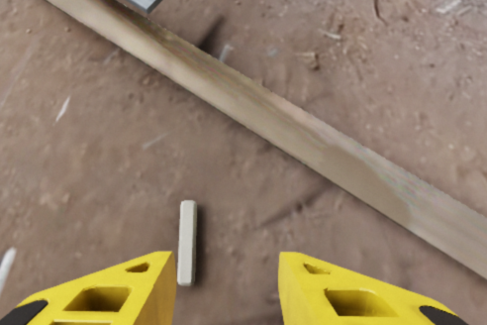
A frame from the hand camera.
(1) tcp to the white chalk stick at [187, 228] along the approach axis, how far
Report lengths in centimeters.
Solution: 4.1 centimeters
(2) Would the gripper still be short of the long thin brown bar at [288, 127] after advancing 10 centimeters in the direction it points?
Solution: no
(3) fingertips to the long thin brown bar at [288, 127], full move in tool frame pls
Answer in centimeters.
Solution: 3.0 centimeters right / 1.4 centimeters up / 7.6 centimeters forward
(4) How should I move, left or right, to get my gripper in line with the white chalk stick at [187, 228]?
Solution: left
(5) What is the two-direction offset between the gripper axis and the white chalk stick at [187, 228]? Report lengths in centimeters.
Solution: 1.6 centimeters left / 2.1 centimeters down
